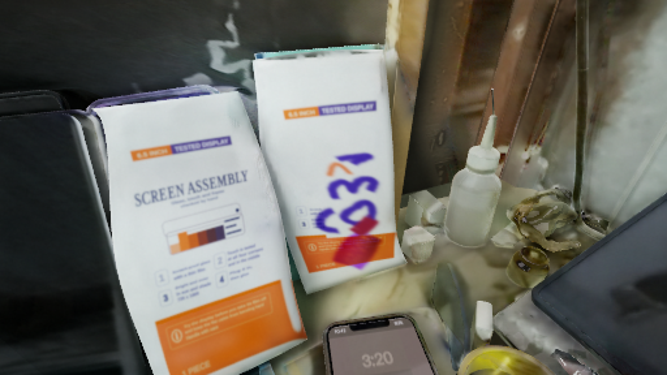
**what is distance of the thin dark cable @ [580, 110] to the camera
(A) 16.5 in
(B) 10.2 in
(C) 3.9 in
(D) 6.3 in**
B

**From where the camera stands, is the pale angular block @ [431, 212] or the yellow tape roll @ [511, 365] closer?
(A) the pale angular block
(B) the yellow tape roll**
B

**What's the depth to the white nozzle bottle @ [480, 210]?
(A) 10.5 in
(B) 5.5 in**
A

